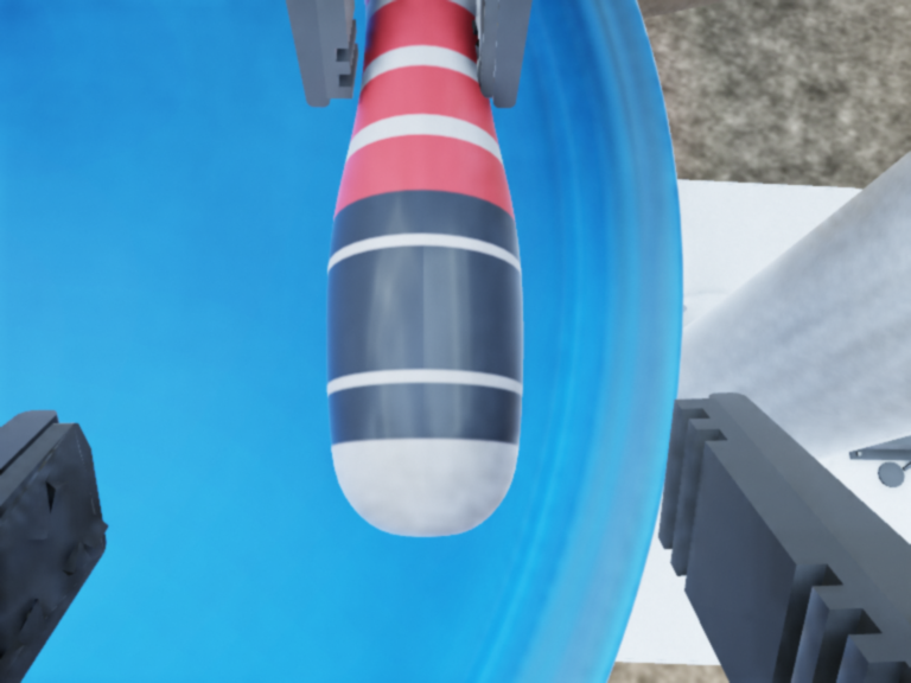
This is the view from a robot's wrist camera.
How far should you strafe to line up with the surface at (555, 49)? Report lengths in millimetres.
right 52 millimetres
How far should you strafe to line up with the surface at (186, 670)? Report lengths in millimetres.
left 65 millimetres
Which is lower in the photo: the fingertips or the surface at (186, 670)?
the surface at (186, 670)
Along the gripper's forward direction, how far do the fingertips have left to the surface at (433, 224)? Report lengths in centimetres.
3.6 centimetres
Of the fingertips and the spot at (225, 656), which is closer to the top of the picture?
the fingertips
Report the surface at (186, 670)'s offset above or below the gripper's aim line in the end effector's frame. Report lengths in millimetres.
down 121 millimetres
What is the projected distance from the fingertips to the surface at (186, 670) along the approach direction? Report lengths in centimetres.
9.3 centimetres
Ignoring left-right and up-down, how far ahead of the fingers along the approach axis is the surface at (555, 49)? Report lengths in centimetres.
21.3 centimetres
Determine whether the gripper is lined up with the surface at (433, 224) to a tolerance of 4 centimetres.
yes
